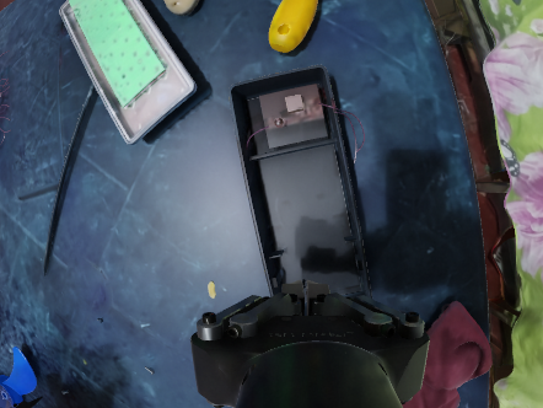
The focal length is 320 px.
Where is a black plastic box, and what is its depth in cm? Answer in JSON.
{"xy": [280, 151], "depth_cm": 24.1}
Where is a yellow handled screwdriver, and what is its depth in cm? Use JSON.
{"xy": [294, 16], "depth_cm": 21.3}
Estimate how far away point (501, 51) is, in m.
0.56
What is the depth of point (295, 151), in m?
0.25
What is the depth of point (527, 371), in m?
0.71
